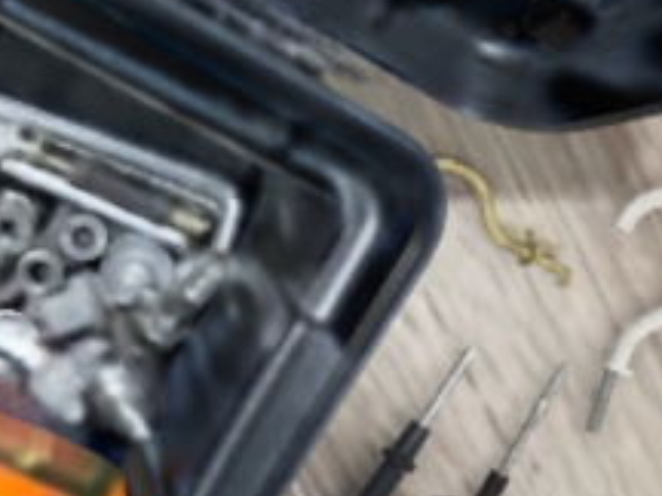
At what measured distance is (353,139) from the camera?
0.471 feet

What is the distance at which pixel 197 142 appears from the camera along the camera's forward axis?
0.178 metres

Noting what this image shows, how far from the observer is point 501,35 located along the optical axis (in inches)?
5.58

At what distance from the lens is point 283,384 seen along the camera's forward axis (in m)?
0.158

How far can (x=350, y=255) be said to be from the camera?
0.510 ft

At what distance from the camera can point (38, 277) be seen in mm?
179

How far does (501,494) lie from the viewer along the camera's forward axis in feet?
0.847

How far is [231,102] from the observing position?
0.142 meters
